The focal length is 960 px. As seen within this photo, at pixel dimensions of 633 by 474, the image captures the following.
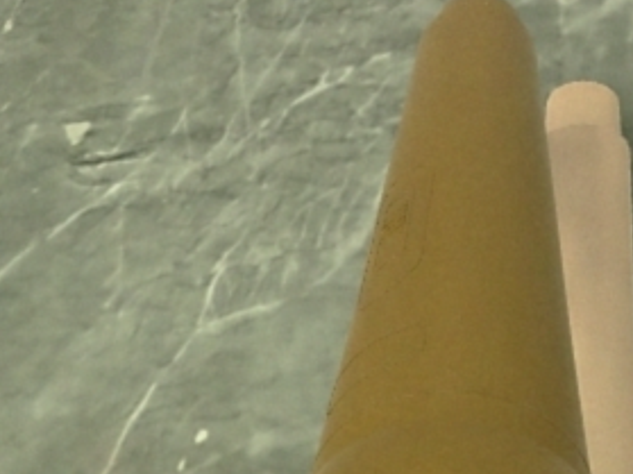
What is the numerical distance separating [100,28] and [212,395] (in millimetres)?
170

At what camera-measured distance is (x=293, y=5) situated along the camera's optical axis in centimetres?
39.2

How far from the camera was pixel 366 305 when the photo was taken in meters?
0.14

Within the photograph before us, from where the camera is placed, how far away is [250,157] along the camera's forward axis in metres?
0.36

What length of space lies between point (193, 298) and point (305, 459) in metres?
0.07

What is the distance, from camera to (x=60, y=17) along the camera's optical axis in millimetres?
417

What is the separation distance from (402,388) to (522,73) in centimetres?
11.2

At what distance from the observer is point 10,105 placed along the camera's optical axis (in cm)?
39.9

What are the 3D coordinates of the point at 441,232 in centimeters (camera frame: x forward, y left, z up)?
(14.1, -1.8, 0.1)

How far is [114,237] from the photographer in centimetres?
35.9

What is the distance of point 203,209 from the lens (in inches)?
14.00

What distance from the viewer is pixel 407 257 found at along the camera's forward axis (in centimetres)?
13.9

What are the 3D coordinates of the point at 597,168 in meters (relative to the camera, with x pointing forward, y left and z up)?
(0.290, -0.087, 0.021)

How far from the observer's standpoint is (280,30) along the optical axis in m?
0.39

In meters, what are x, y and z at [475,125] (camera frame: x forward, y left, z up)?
(0.173, -0.029, 0.020)
